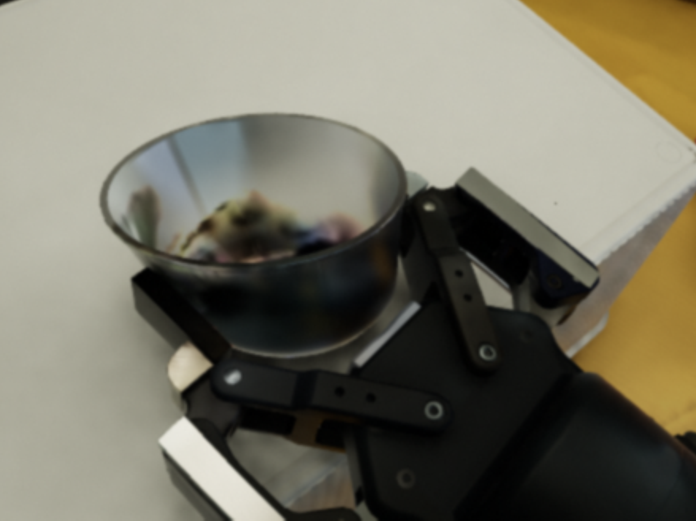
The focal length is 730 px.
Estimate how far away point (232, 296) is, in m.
0.211
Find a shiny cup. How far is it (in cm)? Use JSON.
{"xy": [282, 186], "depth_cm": 26.7}
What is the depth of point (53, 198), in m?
0.290
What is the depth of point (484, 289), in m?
0.298
